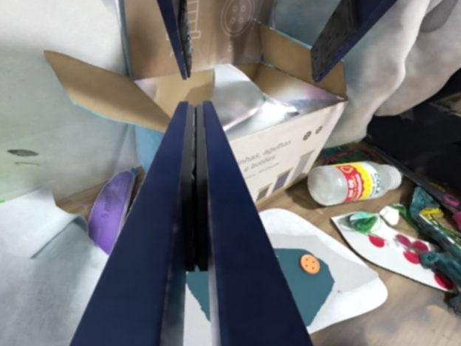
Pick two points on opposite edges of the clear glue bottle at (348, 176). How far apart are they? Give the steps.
Actual size ≈ 3.6 cm
Edges: (347, 163), (351, 201)
Apparent size = √((351 − 347)² + (201 − 163)²) = 38 px
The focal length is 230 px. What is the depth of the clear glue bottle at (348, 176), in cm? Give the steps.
Distance = focal length × actual size ÷ apparent size = 230 × 3.6 ÷ 38 = 21.8 cm
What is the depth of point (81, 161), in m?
0.235
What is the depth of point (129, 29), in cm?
17.6
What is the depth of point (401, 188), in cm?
24.8
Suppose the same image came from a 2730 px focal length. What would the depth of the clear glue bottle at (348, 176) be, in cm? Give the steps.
Distance = focal length × actual size ÷ apparent size = 2730 × 3.6 ÷ 38 = 258.6 cm
